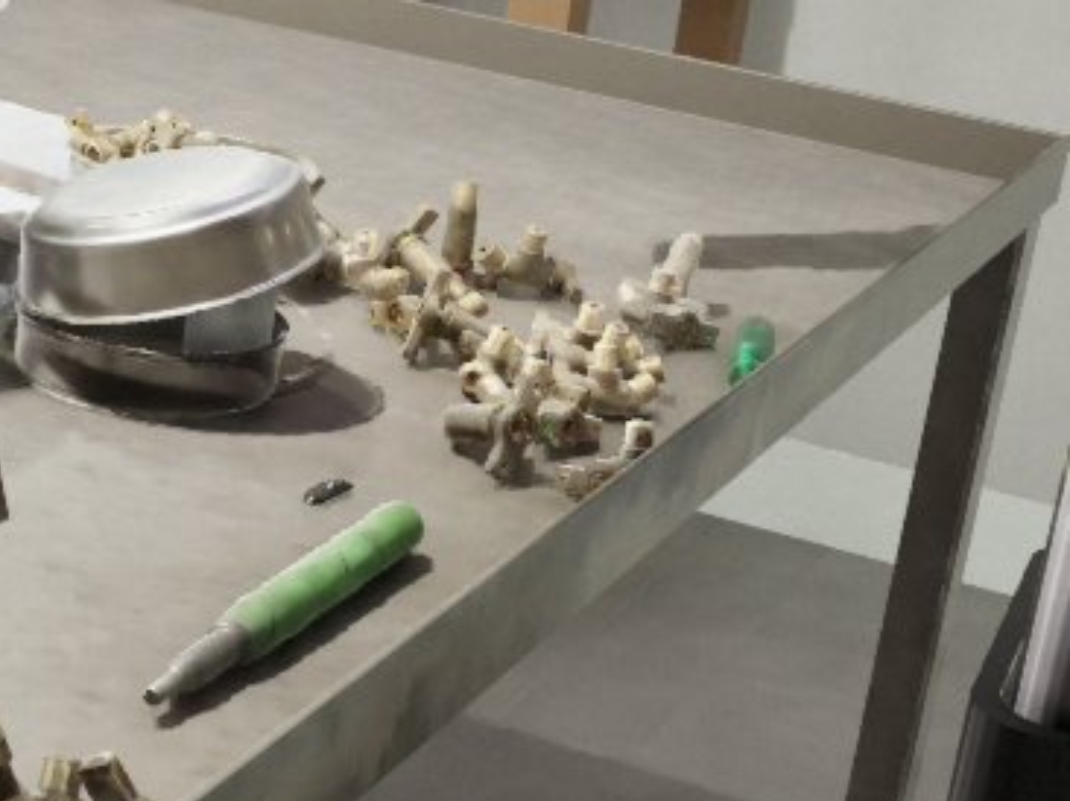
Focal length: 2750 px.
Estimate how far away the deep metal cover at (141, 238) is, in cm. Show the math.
True size ~ 9.9 cm
Opposite edges: (20, 263), (312, 205)
Apparent size = sqrt((312 - 20)**2 + (263 - 205)**2) = 298 px
Depth = focal length * true size / apparent size = 2750 * 9.9 / 298 = 91.4 cm
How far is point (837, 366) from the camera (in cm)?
105.3
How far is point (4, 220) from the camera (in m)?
1.036
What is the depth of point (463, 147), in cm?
137.5
